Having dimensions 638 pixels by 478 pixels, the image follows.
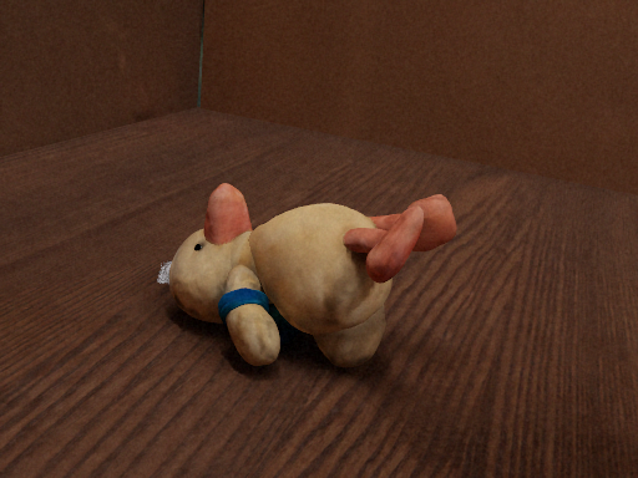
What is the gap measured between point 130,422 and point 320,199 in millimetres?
345

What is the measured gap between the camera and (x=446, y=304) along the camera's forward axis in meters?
0.438

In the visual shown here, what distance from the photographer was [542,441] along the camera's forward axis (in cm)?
31.4

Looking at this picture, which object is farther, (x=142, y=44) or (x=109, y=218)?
(x=142, y=44)

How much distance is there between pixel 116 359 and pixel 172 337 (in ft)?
0.109

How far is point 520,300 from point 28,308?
29.4cm

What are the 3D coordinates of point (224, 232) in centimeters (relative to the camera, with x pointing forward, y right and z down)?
(36.3, -4.8, -0.3)

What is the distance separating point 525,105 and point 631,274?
0.976 feet

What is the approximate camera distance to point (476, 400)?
0.339 metres

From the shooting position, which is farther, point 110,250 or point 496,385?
point 110,250

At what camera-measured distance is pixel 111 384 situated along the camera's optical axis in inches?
12.44

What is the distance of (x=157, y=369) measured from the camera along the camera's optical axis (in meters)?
0.332

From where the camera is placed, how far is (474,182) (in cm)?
72.8

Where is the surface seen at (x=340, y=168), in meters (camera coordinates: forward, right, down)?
(0.716, 0.022, -0.071)

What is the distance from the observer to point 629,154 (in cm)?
74.9

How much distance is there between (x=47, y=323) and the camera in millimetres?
359

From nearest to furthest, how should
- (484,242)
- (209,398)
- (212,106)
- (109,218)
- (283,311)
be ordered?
1. (209,398)
2. (283,311)
3. (109,218)
4. (484,242)
5. (212,106)

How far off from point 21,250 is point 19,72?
243mm

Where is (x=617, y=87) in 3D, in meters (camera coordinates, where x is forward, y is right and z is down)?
(0.733, 0.307, -0.156)

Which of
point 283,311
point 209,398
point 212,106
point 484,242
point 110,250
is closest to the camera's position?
point 209,398

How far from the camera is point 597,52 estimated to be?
0.729m

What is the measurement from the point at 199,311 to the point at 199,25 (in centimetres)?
60.6

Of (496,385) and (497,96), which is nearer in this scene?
(496,385)
